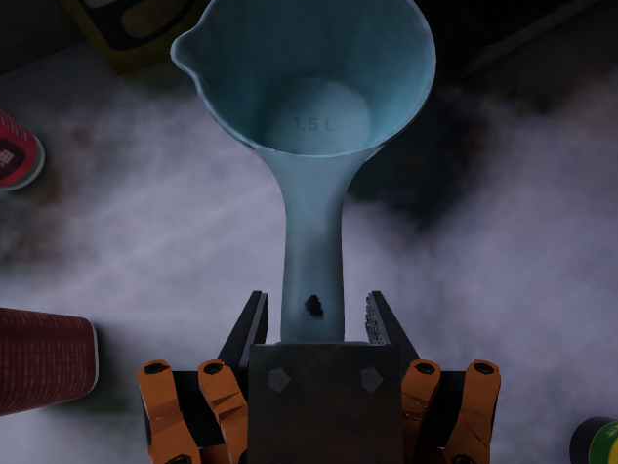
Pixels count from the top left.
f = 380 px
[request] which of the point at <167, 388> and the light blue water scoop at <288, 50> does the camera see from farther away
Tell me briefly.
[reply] The light blue water scoop at <288, 50>.
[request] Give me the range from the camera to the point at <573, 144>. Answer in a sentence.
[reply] That's 355 mm.
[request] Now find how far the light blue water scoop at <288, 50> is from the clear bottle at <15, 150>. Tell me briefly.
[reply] approx 252 mm
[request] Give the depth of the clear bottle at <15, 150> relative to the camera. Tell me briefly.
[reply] Roughly 319 mm from the viewpoint.
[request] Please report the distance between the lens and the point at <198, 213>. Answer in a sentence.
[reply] Its depth is about 341 mm.
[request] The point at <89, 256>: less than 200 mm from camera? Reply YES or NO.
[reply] NO
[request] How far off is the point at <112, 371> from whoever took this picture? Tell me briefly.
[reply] 304 mm or so.
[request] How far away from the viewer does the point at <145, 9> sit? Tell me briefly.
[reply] Somewhere near 336 mm.
